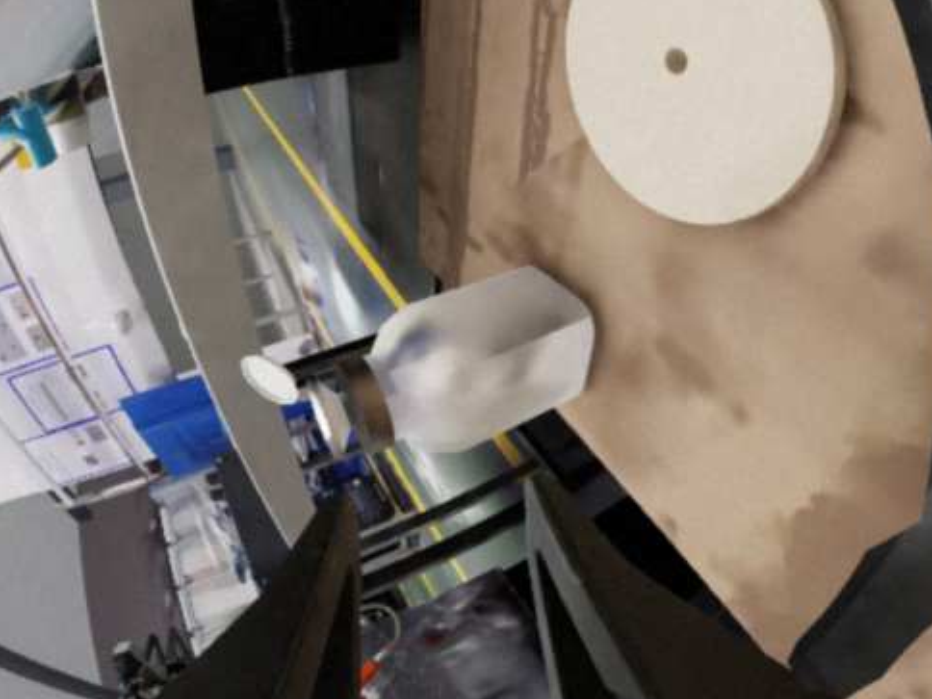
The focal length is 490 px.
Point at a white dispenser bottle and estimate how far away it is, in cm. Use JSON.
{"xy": [466, 395], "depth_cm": 18.3}
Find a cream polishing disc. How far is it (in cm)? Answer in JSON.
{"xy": [709, 104], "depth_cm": 11.5}
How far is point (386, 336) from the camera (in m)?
0.201
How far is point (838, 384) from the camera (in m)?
0.108
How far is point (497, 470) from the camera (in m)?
1.684
